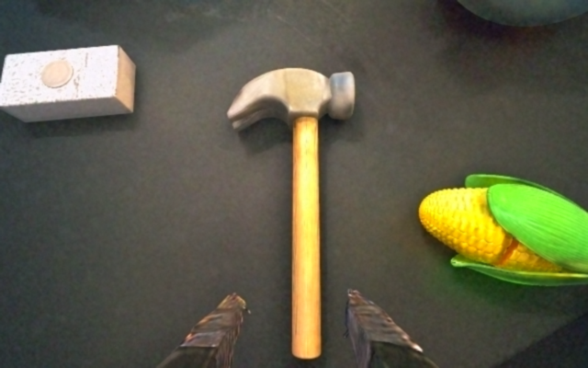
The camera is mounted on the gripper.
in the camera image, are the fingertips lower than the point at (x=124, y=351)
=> no
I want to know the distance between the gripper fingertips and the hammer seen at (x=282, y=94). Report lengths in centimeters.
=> 10.8 cm
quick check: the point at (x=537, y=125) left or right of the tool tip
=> right
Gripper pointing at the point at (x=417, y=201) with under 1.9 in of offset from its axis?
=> no
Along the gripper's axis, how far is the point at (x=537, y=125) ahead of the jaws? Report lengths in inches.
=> 4.2 in
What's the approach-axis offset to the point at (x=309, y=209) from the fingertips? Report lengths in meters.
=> 0.055 m
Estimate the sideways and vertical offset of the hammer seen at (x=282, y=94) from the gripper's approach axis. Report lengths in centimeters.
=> left 0.8 cm, up 5.6 cm
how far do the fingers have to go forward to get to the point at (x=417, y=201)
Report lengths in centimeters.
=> 7.3 cm
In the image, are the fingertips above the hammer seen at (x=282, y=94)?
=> no
